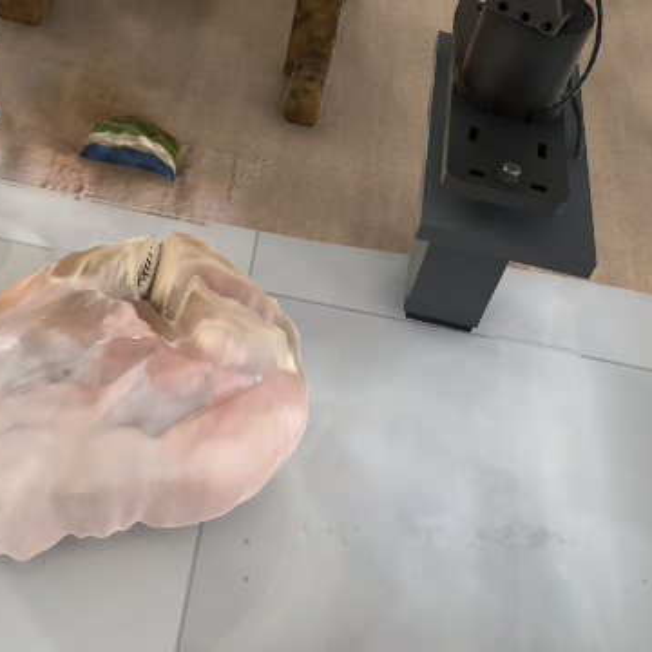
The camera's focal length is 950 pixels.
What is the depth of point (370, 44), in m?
0.94
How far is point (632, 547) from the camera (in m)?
0.61
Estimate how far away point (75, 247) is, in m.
0.70
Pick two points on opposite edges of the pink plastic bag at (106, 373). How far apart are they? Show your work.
Physical span: about 15.2 cm
Endpoints: (80, 252), (138, 521)
Span in pixels = sqrt((138 - 80)^2 + (521 - 252)^2) = 275 px
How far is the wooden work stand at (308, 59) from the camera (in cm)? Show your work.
Physical span: about 4.2 cm
Endpoints: (286, 56), (331, 64)
Span in pixels = sqrt((331 - 286)^2 + (64 - 56)^2) = 46 px
Depth = focal length * physical span / span in pixels = 950 * 4.2 / 46 = 86.7 cm
